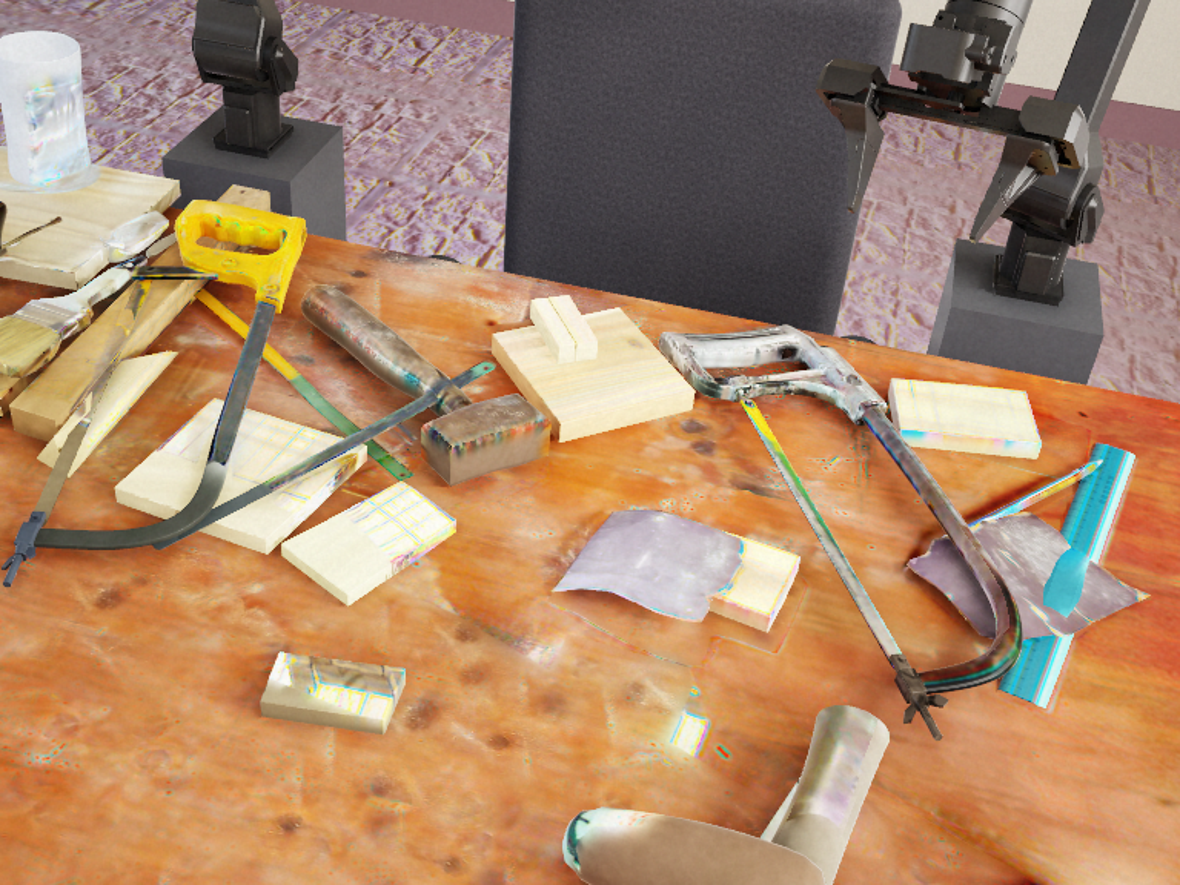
Q1. What width must the gripper clear to close on the small pale wood block at pixel (580, 337) in metres?
A1. 0.037

Q2. Distance from the small pale wood block at pixel (580, 337) to the brown hammer at pixel (461, 446) in metres?
A2. 0.179

Q3. Could you estimate how far the blue ruler at pixel (1062, 598) is from the camera in metres?
A3. 0.996

